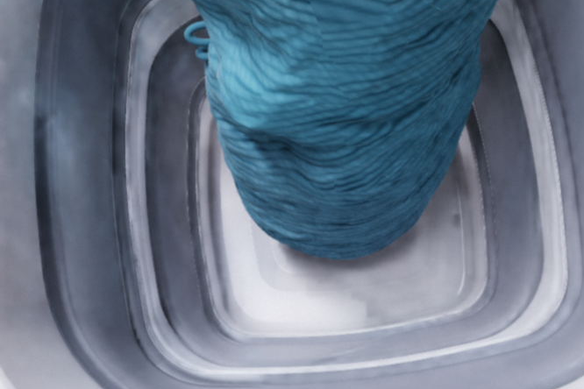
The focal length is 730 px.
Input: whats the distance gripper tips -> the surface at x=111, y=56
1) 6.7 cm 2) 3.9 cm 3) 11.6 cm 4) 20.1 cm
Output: 4
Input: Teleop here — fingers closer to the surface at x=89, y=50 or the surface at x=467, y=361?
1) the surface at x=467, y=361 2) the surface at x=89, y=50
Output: 1
